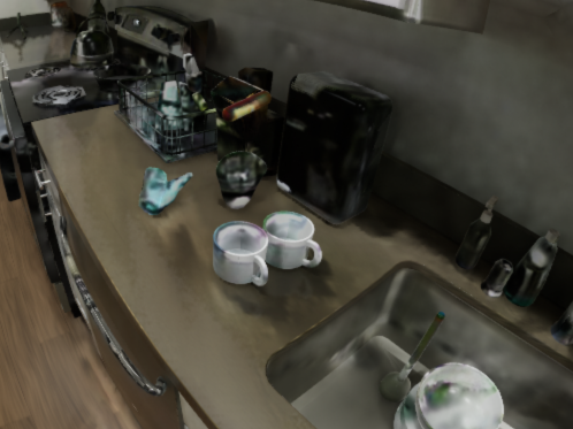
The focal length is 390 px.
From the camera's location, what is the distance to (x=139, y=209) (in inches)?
29.19

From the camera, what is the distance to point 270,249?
647mm

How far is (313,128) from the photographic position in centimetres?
72.5

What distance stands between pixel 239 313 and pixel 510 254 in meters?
0.550

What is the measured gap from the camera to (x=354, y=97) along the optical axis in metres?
0.651

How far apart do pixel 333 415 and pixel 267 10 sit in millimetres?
1036

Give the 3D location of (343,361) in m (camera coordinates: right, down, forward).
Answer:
(0.120, 0.314, 0.774)

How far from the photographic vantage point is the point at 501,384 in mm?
652

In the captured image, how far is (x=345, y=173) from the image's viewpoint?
2.324 ft

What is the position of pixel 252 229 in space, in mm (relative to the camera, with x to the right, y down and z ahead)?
(-57, 26, 652)

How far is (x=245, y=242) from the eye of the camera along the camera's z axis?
2.200ft

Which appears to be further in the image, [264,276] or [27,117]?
[27,117]

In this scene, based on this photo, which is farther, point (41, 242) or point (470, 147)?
point (41, 242)

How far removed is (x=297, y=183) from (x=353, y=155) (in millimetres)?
164

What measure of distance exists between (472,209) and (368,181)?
23.1 centimetres

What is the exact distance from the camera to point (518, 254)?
2.268 ft

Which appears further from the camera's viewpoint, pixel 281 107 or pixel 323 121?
pixel 281 107

